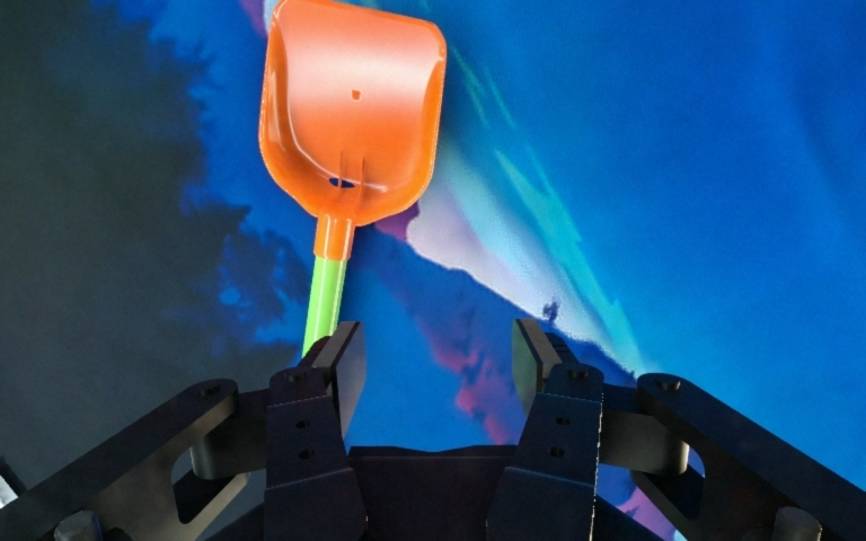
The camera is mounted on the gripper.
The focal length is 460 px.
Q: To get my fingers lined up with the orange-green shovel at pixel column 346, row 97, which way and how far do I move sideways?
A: 2.1 in to the left.
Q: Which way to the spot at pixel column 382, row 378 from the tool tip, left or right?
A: Left.
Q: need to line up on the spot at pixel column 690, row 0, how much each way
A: 5.7 in to the right / 5.9 in up.
